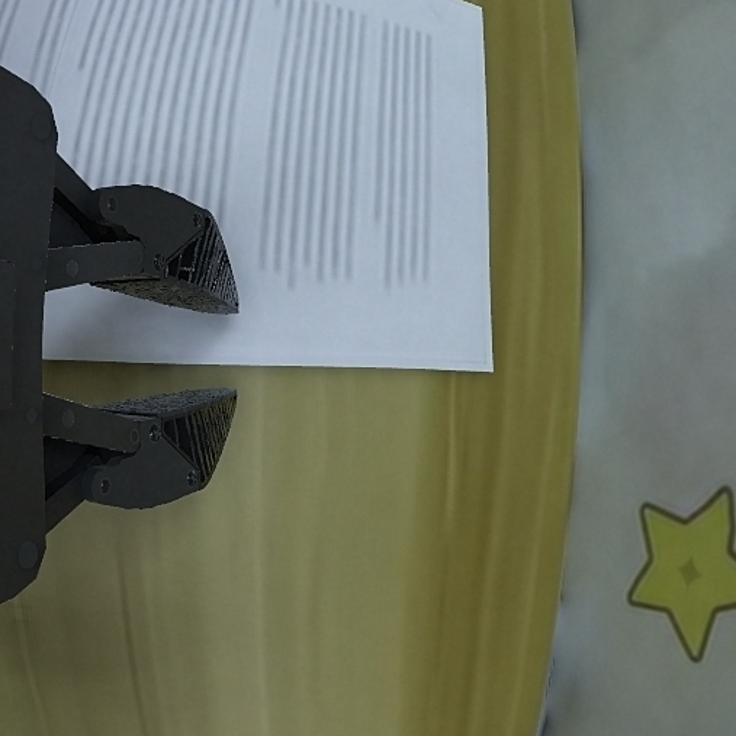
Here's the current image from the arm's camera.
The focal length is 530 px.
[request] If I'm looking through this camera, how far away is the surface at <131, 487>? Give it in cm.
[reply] 12 cm
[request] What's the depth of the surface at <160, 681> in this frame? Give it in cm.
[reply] 20 cm
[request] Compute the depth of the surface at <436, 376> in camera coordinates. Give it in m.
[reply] 0.25 m
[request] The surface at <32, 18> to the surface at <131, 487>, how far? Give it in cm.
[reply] 21 cm
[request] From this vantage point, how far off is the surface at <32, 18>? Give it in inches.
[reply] 6 in
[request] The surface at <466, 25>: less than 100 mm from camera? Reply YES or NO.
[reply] NO
